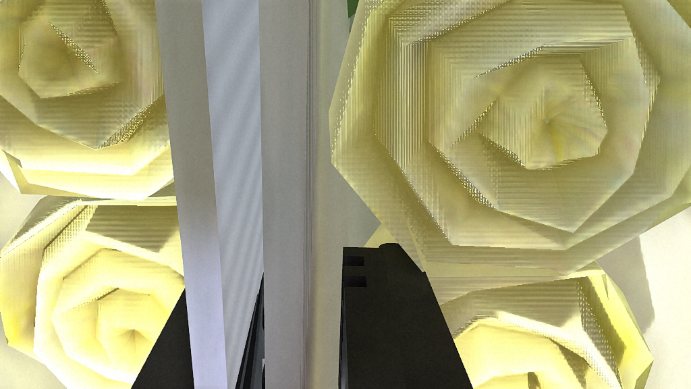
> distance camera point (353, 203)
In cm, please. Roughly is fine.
Approximately 25 centimeters
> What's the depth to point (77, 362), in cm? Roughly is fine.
Approximately 9 centimeters
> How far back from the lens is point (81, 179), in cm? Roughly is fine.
Approximately 7 centimeters
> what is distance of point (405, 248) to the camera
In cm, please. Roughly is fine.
Approximately 6 centimeters
